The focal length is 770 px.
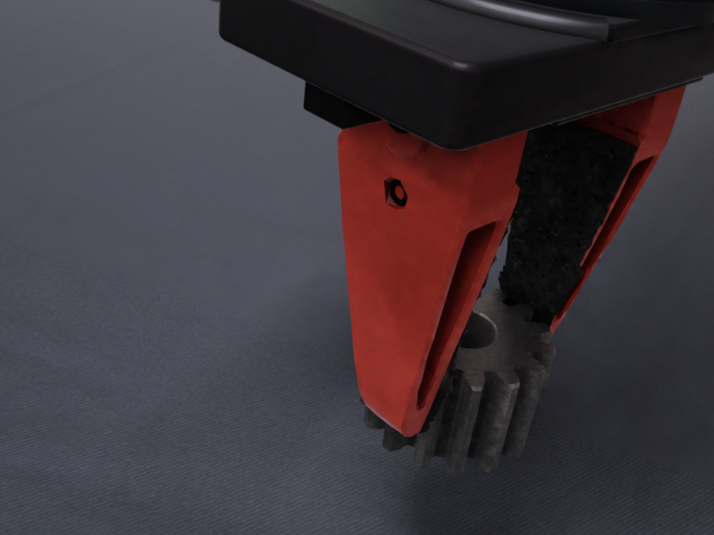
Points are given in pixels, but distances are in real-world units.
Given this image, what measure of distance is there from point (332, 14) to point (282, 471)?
15.7 centimetres

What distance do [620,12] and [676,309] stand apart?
23.7 centimetres

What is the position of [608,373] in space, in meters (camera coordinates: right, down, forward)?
(0.092, 0.039, 0.279)

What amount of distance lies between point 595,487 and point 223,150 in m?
0.26

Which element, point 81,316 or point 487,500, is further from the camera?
point 81,316

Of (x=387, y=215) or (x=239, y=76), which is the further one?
(x=239, y=76)

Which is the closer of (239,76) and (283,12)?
(283,12)

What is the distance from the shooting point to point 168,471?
22.3cm

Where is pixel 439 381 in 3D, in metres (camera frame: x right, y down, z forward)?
(0.017, 0.023, 0.153)

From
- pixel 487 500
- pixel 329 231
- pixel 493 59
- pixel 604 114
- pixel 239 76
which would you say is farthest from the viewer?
pixel 239 76

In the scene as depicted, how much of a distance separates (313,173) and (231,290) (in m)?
0.11

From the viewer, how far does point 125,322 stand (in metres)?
0.28

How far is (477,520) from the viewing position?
218 millimetres

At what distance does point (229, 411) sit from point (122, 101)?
25.9 centimetres

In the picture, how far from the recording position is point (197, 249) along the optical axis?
1.053ft

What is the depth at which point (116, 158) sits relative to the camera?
0.38m

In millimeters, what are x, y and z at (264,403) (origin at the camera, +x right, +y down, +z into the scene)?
(-30, 44, 249)

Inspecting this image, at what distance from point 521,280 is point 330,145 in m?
0.25

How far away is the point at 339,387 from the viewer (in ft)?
0.85

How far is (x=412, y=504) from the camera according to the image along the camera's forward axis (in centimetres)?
22.1

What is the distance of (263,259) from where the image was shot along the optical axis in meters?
0.32

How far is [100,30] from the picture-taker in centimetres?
54.0

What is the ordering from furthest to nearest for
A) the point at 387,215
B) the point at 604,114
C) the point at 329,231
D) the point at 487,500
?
the point at 329,231 > the point at 487,500 > the point at 604,114 > the point at 387,215
